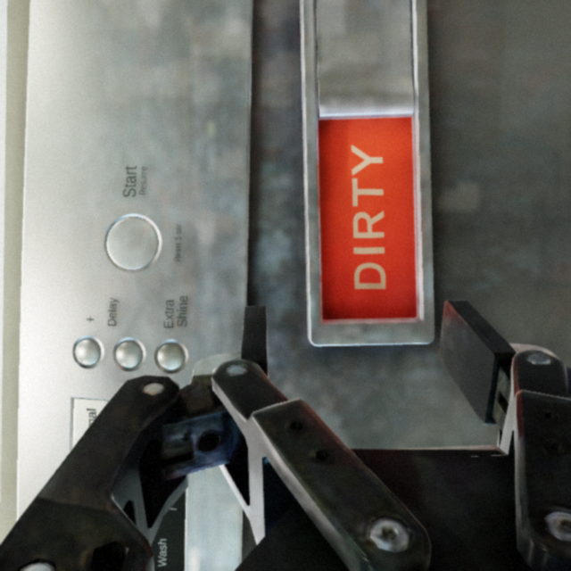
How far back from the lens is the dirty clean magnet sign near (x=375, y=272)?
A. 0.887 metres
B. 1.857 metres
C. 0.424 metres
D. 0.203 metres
D. 0.203 metres
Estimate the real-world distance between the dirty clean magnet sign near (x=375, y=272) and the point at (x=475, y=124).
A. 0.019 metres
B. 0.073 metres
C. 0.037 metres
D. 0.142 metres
B. 0.073 metres
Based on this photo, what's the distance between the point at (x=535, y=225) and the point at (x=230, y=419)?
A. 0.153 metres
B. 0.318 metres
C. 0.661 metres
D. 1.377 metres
A. 0.153 metres
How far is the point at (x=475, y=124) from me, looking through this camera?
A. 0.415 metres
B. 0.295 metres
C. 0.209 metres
C. 0.209 metres
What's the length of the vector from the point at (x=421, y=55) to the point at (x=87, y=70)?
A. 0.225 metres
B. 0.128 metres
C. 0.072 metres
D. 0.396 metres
B. 0.128 metres
